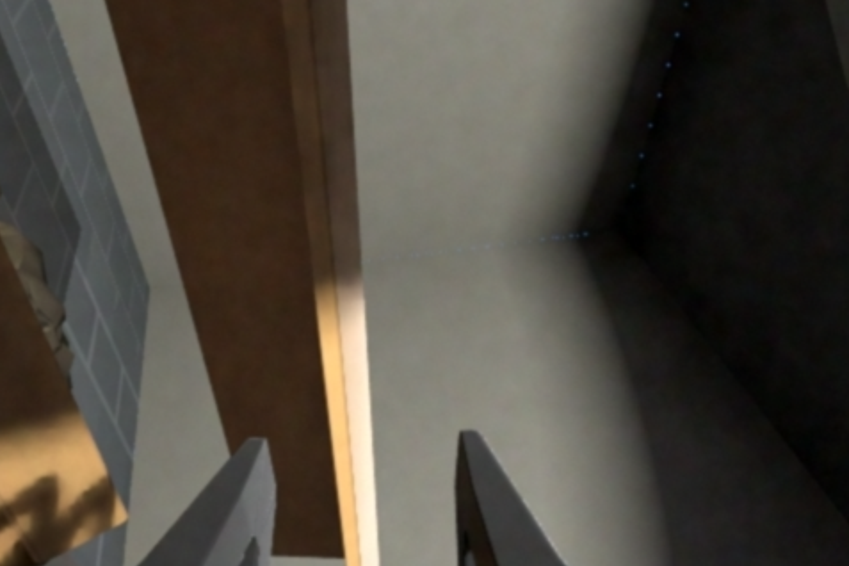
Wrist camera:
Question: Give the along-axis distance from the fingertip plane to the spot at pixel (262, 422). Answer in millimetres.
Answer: 69 mm

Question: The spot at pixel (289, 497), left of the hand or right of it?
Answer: Left

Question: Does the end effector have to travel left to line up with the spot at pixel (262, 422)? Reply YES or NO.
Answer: YES

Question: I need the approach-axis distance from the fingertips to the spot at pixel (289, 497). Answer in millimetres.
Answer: 69 mm

